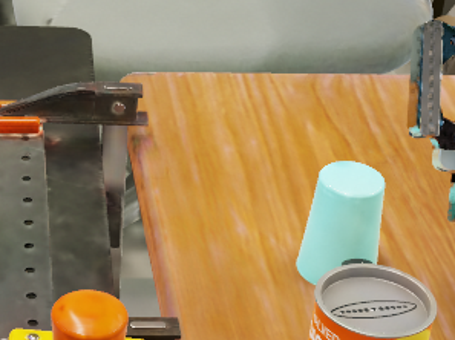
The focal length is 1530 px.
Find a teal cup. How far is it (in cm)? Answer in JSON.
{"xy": [346, 193], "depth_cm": 89.2}
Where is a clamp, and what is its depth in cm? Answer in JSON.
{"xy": [42, 107], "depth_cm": 104.3}
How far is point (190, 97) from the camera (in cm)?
111.5
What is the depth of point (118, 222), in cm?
108.7
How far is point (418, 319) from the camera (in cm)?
82.3
